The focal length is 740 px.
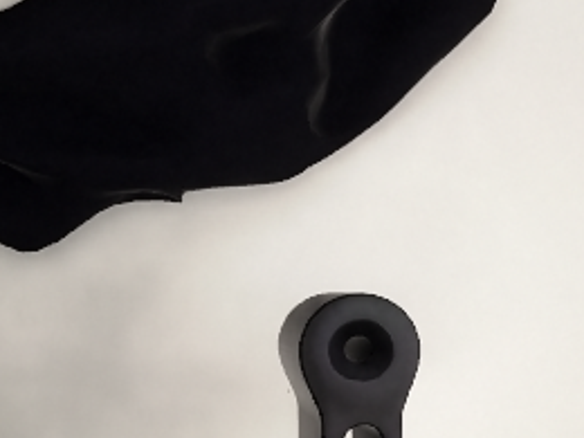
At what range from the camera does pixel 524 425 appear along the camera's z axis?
414mm

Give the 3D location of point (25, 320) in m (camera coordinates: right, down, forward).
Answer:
(-0.125, 0.050, 0.369)

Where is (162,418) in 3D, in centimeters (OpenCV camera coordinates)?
(-6.4, 10.1, 37.6)

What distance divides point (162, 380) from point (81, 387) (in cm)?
3.8

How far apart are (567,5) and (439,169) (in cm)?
13.5

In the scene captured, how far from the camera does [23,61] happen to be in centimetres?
31.2

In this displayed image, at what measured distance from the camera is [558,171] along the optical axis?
43.5 cm

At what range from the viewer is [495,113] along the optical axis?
1.413ft

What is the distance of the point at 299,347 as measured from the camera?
0.148m

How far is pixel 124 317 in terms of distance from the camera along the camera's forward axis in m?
0.378

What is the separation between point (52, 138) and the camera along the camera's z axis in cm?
34.3

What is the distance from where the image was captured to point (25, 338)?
0.368 m

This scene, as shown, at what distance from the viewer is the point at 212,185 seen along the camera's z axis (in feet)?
1.219

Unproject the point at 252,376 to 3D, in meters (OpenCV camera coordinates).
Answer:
(-0.019, 0.083, 0.387)
